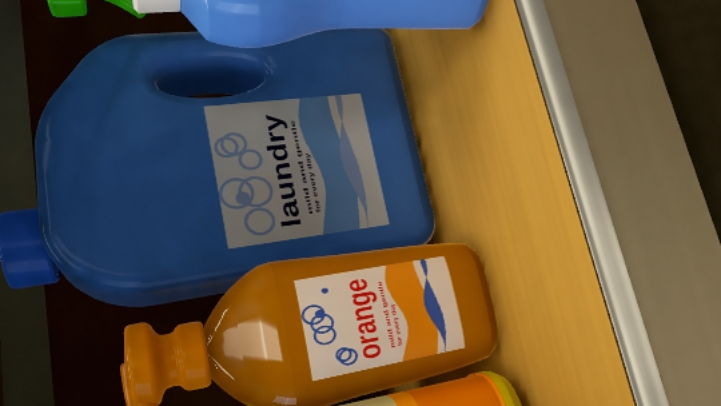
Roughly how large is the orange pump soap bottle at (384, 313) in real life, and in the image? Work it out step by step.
Physical span ~ 16.5 cm
Endpoints: (208, 355), (488, 289)
Span in the image = sqrt((488 - 208)**2 + (355 - 289)**2) = 288 px
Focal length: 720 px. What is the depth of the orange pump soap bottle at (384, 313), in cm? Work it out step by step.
Distance = focal length * physical span / span in the image = 720 * 16.5 / 288 = 41.2 cm
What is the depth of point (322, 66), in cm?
50.6
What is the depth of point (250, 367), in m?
0.388
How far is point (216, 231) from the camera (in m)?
0.453
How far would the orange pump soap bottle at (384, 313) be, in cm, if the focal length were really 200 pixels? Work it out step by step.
Distance = focal length * physical span / span in the image = 200 * 16.5 / 288 = 11.5 cm
